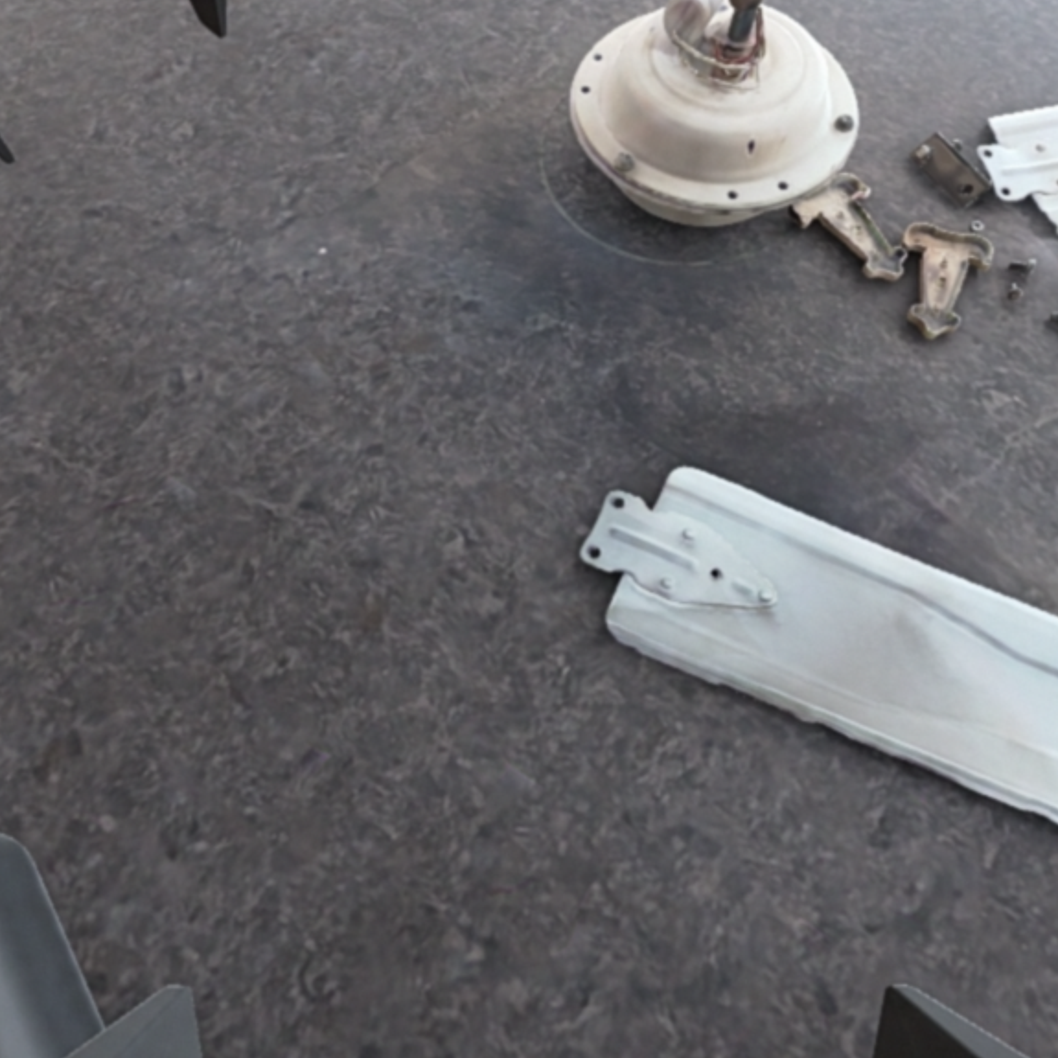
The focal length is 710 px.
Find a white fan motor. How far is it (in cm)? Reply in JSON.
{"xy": [729, 105], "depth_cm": 43.4}
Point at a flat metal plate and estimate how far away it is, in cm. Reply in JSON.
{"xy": [941, 157], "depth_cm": 51.3}
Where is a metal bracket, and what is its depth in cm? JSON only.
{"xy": [937, 253], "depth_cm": 48.6}
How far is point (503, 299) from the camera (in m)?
0.483
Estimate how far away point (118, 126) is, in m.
0.541
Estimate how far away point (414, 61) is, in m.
0.563
